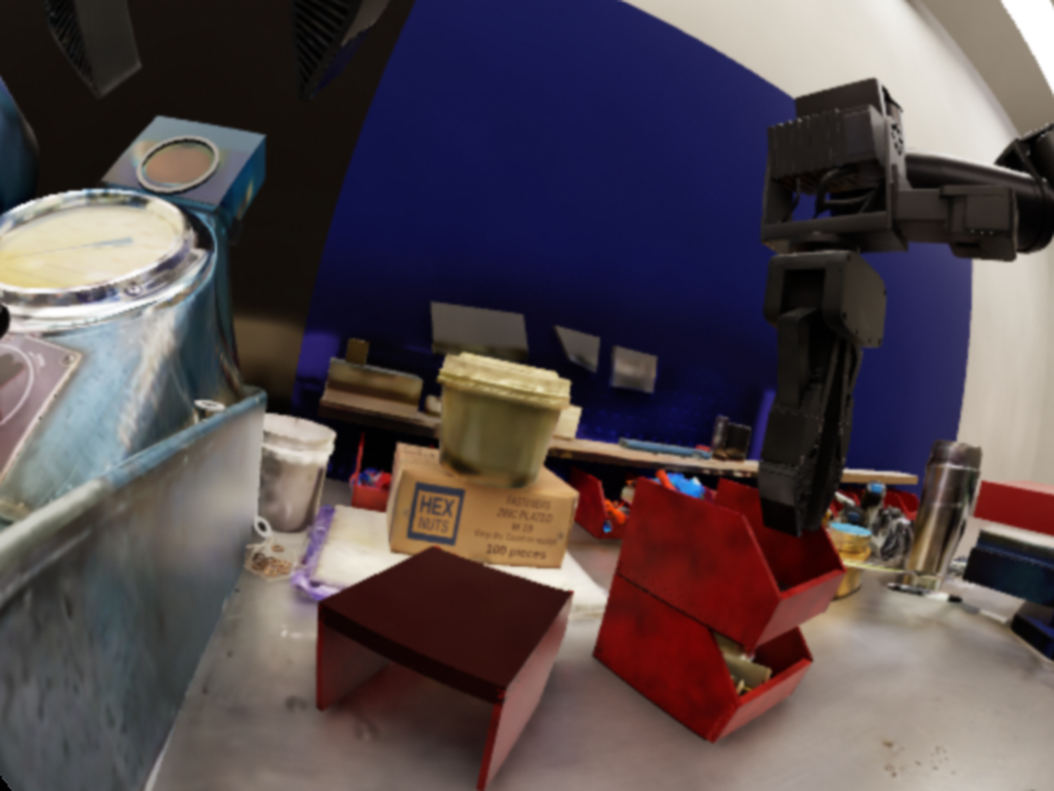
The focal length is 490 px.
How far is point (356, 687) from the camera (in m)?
0.219
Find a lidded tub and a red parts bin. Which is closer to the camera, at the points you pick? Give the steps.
Lidded tub: at (501, 451), depth ≈ 41.2 cm
Red parts bin: at (707, 569), depth ≈ 26.4 cm
Depths: 26.4 < 41.2
Closer: red parts bin
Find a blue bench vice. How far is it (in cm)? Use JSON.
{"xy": [1039, 567], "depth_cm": 34.1}
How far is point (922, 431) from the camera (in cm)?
113.6
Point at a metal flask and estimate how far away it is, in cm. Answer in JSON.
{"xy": [944, 528], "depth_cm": 48.8}
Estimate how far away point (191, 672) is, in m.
0.165
